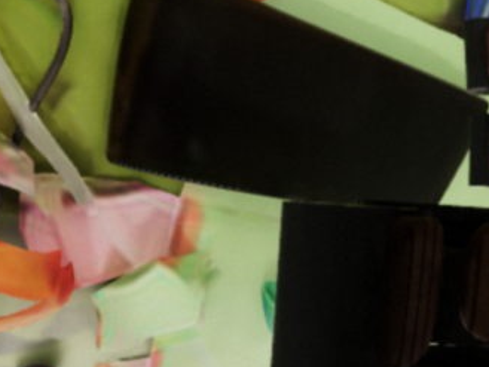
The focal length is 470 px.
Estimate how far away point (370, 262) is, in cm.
4.5
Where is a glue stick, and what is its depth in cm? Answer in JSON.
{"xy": [12, 95], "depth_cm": 16.5}
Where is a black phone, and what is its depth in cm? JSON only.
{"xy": [344, 107], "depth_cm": 19.8}
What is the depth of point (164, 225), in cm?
21.8
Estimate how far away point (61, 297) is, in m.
0.185
